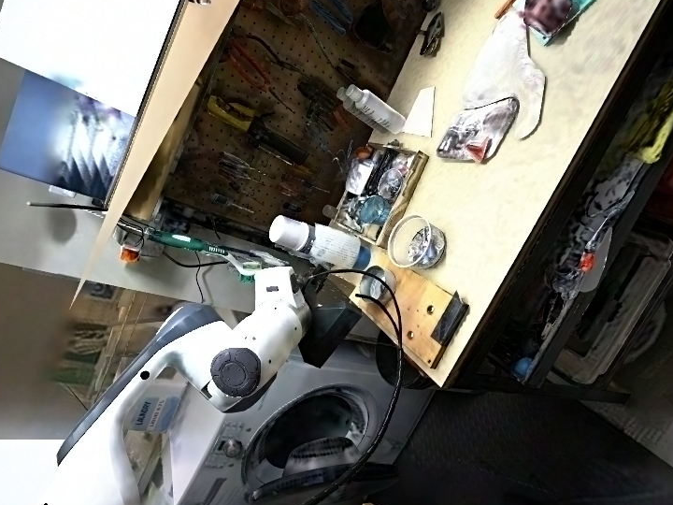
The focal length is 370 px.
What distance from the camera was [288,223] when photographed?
2.644 feet

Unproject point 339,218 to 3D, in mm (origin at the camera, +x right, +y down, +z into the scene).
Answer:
(10, -96, 1045)

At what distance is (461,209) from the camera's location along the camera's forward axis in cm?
76.0

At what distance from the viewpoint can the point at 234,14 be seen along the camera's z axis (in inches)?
25.04

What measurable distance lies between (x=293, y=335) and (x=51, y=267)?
701mm

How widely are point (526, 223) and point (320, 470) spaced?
0.948m

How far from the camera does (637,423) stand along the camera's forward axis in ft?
3.771

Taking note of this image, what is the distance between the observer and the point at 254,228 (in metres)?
1.040

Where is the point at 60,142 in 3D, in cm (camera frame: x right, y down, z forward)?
(-48.1, -19.2, 64.9)

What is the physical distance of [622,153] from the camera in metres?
0.688

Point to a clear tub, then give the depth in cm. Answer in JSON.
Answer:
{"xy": [404, 250], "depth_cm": 82.3}

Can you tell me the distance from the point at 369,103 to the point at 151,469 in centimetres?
201.8

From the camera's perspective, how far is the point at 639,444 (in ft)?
3.696

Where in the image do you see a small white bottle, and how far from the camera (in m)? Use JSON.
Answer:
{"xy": [365, 99], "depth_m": 0.893}

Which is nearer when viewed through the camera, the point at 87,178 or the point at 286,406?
the point at 87,178

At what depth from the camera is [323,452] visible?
1.280 meters

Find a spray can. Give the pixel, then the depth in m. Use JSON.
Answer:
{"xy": [326, 239], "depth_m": 0.858}

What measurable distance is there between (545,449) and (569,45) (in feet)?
4.241

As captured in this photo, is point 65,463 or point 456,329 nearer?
point 65,463

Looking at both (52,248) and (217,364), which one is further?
(52,248)
